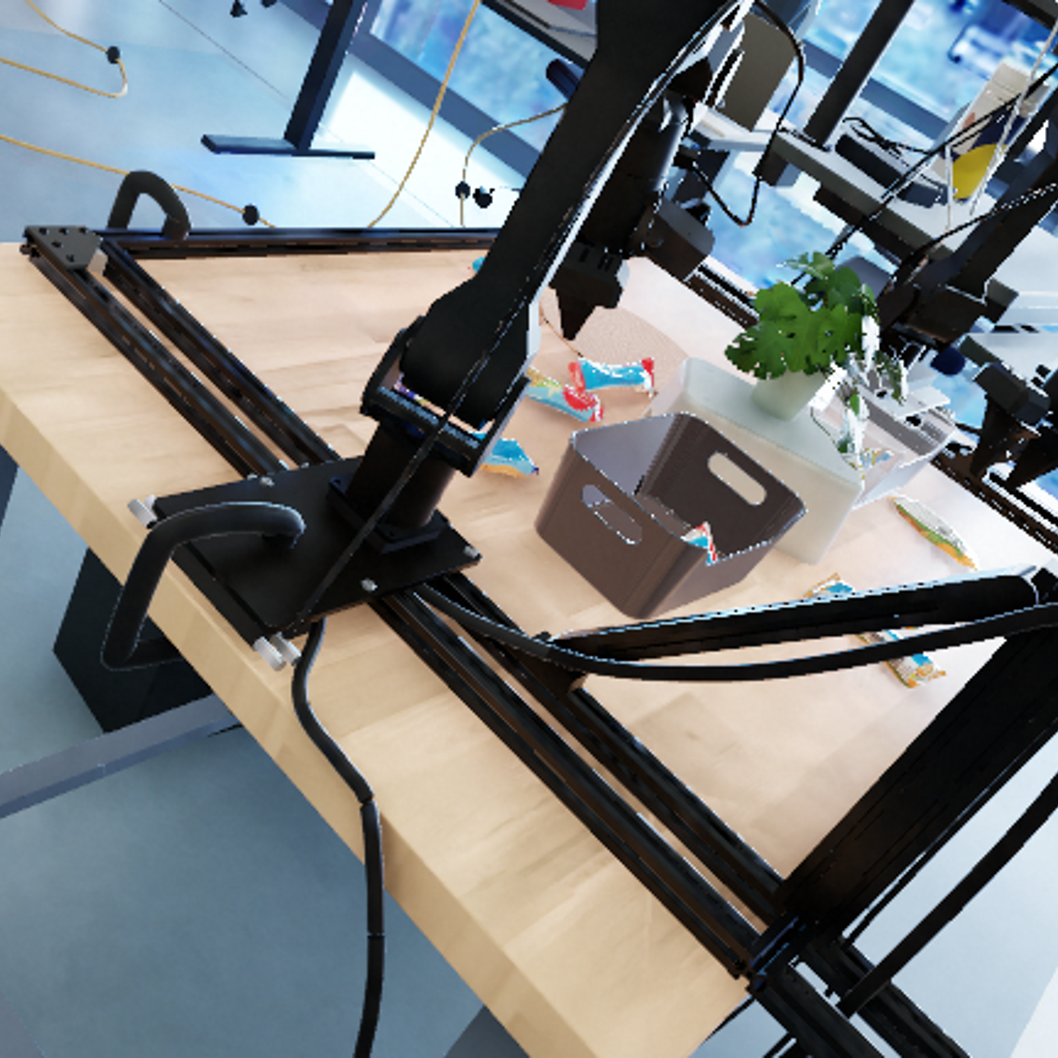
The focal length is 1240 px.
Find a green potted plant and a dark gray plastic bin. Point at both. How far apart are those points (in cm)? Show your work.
Green potted plant: pixel (799, 348), depth: about 102.7 cm
Dark gray plastic bin: pixel (628, 464), depth: about 102.4 cm
Difference across the image: about 17.2 cm
Depth difference = 102.7 - 102.4 = 0.3 cm
Total distance = sqrt(difference across the image^2 + depth difference^2) = sqrt(17.2^2 + 0.3^2) = 17.2 cm
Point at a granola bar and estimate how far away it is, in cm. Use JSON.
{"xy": [562, 402], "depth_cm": 113.4}
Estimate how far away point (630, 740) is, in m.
0.767
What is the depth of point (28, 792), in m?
1.404
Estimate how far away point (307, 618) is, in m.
0.725
